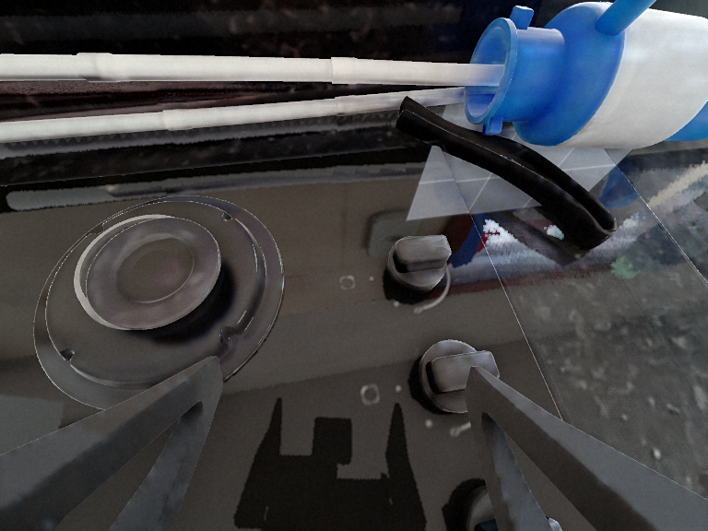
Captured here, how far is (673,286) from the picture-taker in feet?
0.739

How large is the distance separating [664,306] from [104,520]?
351mm

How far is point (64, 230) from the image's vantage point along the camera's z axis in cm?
21.4

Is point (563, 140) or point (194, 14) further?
point (563, 140)

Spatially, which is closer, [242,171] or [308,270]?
[308,270]

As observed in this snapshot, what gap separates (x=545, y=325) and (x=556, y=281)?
37mm

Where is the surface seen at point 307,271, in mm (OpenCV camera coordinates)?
(-31, 4, 210)

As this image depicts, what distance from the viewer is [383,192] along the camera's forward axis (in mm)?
246

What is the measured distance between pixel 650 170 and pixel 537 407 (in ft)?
1.194

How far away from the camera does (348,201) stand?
0.240 m

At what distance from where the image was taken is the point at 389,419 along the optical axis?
0.170 meters

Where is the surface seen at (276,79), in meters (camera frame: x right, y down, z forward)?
(-0.056, -0.133, 0.224)

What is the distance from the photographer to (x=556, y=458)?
0.066 metres

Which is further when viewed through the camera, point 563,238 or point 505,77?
point 563,238

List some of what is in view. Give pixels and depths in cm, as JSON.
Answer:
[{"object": "gas knob", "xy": [418, 260], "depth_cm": 18.3}, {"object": "long white rod", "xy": [62, 127], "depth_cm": 25.0}, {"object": "burner cap", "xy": [176, 264], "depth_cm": 16.8}]

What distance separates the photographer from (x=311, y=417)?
0.169 meters

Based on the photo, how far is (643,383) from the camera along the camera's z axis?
19.1 cm

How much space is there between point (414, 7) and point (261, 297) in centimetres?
24.2
